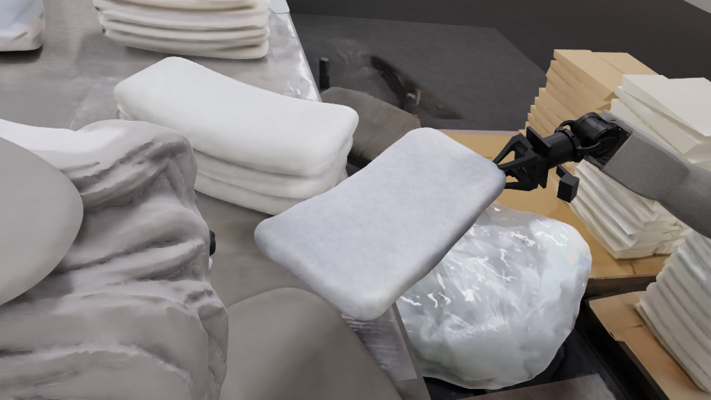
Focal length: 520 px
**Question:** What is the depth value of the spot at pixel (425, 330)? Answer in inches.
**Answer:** Around 59.4 in

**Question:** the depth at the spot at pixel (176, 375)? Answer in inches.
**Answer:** Around 19.1 in

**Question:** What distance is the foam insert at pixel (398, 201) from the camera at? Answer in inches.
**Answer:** Around 31.8 in

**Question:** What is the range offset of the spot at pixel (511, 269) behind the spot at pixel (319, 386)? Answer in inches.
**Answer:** Around 34.0 in

